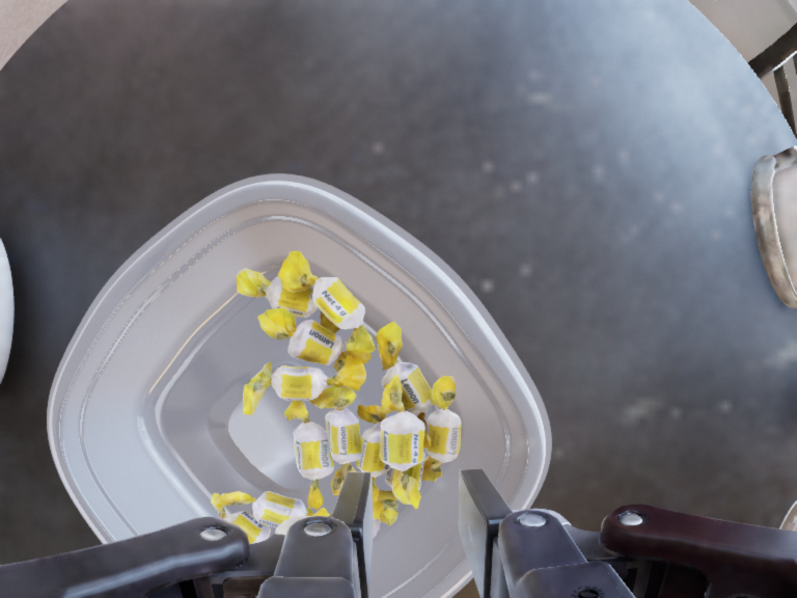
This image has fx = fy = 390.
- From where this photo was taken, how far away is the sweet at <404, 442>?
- 5.8 inches
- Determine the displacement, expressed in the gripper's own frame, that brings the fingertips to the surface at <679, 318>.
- right: 7.1 inches / up: 2.3 inches / forward: 3.9 inches
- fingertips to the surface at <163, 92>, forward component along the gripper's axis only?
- 2.0 inches
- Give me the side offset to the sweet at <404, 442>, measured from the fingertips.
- left: 0.1 inches
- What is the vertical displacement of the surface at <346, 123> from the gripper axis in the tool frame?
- up: 6.3 inches
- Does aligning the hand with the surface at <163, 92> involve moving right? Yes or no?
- no
